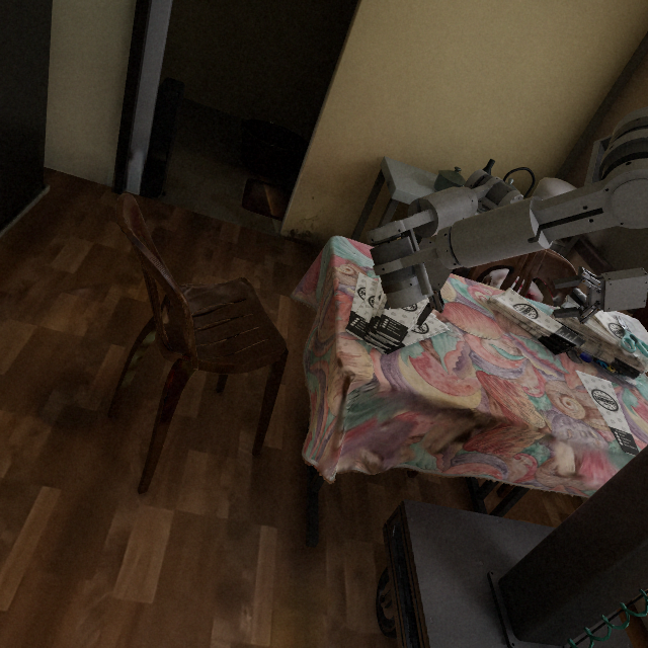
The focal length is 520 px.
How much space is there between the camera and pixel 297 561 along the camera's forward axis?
1593 millimetres

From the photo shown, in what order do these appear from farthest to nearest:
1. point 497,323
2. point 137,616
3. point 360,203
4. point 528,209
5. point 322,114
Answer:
point 360,203 > point 322,114 > point 497,323 > point 137,616 > point 528,209

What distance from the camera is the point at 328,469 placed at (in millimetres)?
1245

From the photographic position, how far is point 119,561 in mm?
1415

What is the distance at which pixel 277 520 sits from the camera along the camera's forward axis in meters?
1.68

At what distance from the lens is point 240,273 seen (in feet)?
8.89

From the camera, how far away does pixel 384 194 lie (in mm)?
3018

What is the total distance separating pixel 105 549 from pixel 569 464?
1.25 m

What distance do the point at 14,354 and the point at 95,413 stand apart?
0.37 m

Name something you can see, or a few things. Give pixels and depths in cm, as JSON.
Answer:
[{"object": "teal scissors", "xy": [630, 339], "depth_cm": 154.3}, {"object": "white paper pack", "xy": [623, 436], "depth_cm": 134.3}]

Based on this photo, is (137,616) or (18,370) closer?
(137,616)

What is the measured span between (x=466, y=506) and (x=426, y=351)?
0.97 meters

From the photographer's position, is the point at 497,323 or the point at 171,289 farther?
the point at 497,323

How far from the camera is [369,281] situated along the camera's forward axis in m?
1.48

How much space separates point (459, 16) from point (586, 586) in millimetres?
2460

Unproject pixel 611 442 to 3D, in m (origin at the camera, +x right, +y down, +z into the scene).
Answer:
(0.717, 0.297, 1.308)

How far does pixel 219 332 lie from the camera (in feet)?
4.98

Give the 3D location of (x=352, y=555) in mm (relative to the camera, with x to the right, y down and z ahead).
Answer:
(92, 741, 1675)
